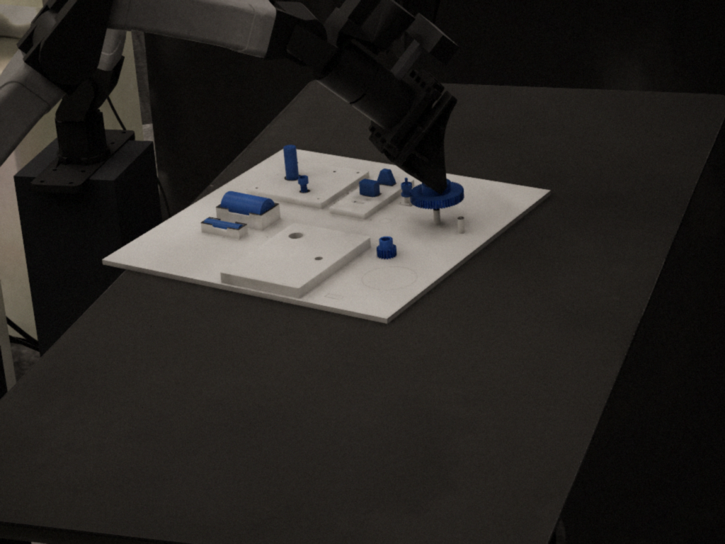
The blue peg at (290, 166) and the large blue gear at (433, 200) sit about 0.8 feet from each other.
Looking through the camera, the thick blue cylinder at (241, 202) is about 7.7 feet away.
Seen from the camera, the large blue gear at (433, 200) lies at a depth of 7.5 feet.
Relative to the camera, point (96, 367) sits at a depth of 6.8 feet.
The camera depth at the blue peg at (290, 166) is 8.1 feet.
From where the picture was taken, point (202, 486) is about 6.0 feet away.
Looking through the camera, point (515, 341) is about 6.8 feet away.
